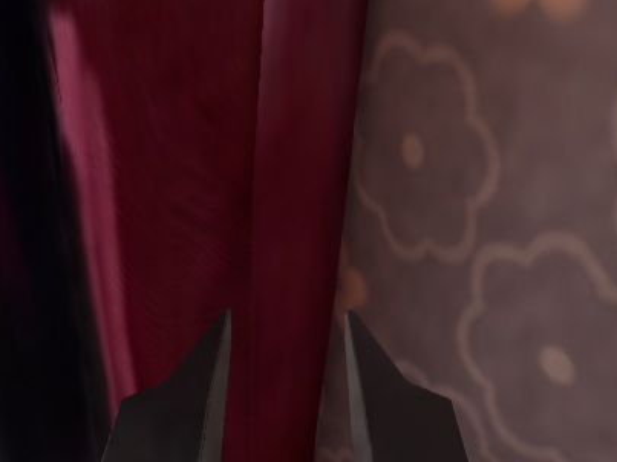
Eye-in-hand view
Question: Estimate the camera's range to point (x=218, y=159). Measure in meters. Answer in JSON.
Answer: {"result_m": 0.155}

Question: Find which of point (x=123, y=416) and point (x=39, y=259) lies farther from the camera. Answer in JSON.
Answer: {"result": "point (x=39, y=259)"}

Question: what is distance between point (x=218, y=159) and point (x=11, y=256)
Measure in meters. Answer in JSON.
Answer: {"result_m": 0.061}

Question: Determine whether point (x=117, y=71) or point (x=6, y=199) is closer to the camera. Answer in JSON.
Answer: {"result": "point (x=117, y=71)"}

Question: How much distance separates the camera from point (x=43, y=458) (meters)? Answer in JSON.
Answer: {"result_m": 0.227}

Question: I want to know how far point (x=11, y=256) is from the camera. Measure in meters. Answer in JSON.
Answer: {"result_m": 0.178}

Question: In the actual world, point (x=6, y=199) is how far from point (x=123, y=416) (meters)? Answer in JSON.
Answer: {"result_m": 0.090}

